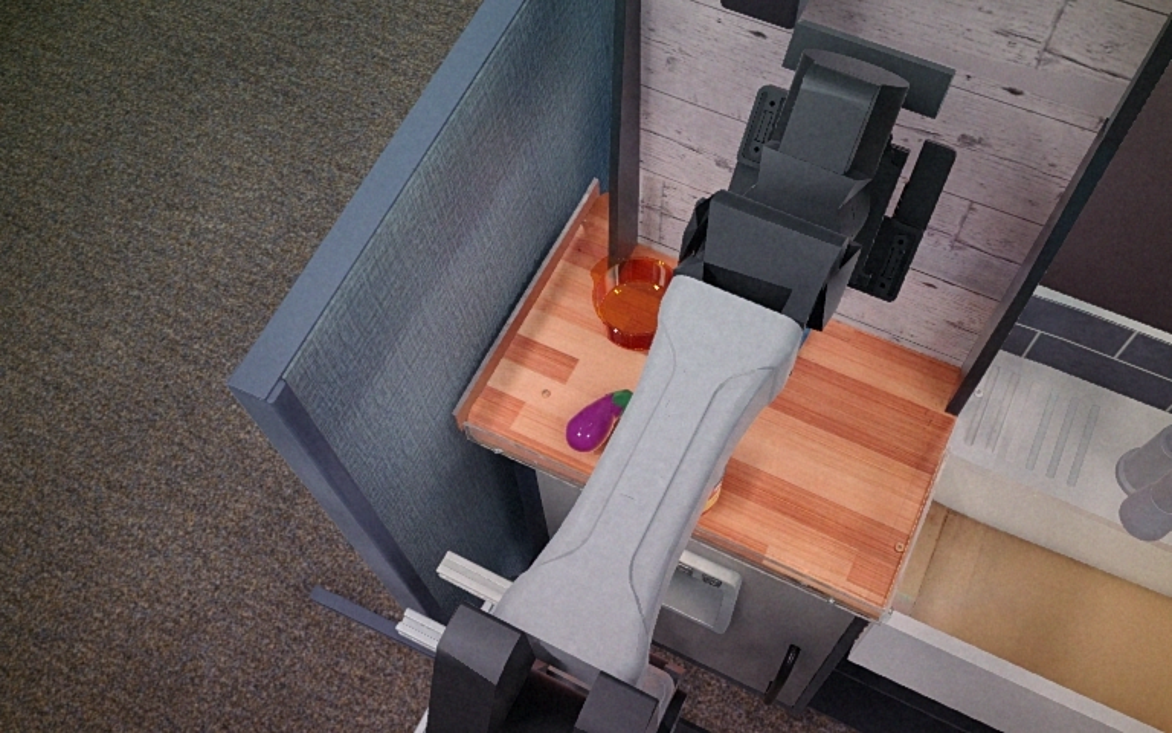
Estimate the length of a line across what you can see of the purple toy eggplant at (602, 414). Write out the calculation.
Physical span: about 7.4 cm
Endpoints: (570, 447), (627, 389)
Span in pixels = sqrt((627 - 570)^2 + (447 - 389)^2) = 81 px
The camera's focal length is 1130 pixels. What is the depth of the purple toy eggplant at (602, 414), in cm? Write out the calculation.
Distance from the camera = focal length * physical span / span in pixels = 1130 * 7.4 / 81 = 103.2 cm
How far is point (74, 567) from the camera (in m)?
1.51
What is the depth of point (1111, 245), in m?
1.52
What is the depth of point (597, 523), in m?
0.48
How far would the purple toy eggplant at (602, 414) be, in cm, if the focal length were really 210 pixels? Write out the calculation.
Distance from the camera = focal length * physical span / span in pixels = 210 * 7.4 / 81 = 19.2 cm
